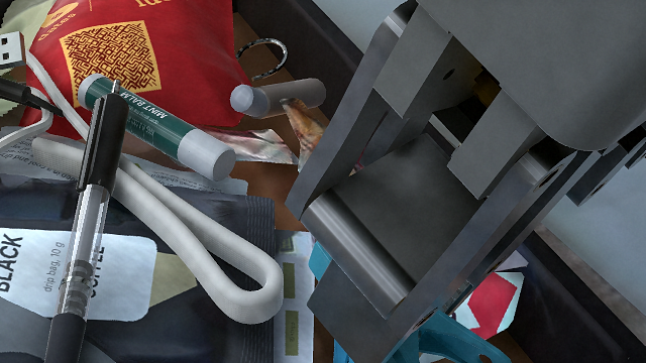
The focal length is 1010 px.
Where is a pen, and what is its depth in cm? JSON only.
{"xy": [71, 300], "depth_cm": 30.4}
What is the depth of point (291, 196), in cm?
18.4
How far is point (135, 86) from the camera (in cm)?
41.2
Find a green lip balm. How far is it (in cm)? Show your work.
Pixel: (168, 134)
Opposite edges: (163, 152), (181, 119)
Size in the image = sqrt((181 - 163)^2 + (152 - 119)^2) = 38 px
True size ≈ 1.4 cm
Depth = focal length * true size / size in the image = 1010 * 1.4 / 38 = 37.2 cm
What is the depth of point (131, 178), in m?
0.35
